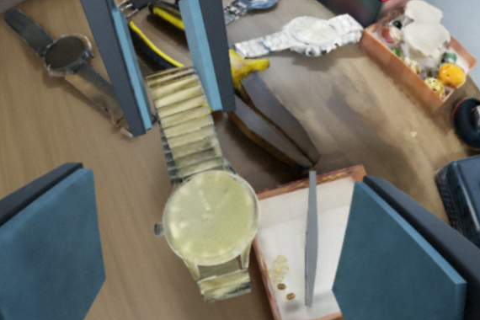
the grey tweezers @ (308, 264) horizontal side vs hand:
Right.
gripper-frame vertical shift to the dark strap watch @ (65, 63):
52 millimeters up.
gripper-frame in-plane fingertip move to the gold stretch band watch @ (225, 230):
Shift 1 millimeter right and 18 millimeters down.
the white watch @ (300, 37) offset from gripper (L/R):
60 millimeters right.
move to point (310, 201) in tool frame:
Shift 53 millimeters right, 40 millimeters down and 124 millimeters forward.
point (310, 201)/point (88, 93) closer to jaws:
Point (310, 201).
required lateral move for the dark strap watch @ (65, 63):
Left.
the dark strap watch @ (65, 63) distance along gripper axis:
201 millimeters.
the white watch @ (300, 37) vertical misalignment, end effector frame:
69 millimeters up.
